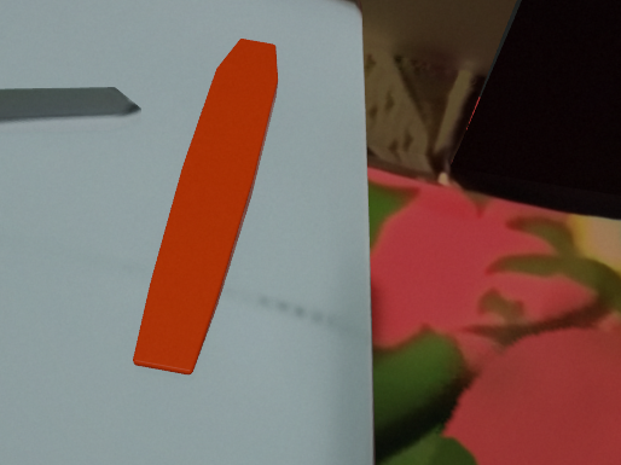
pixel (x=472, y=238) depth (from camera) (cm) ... 40.9
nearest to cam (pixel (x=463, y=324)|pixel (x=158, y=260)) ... pixel (x=158, y=260)
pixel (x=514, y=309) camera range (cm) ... 38.1
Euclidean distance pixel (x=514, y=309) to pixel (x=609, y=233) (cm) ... 8.4
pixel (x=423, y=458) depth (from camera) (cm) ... 32.1
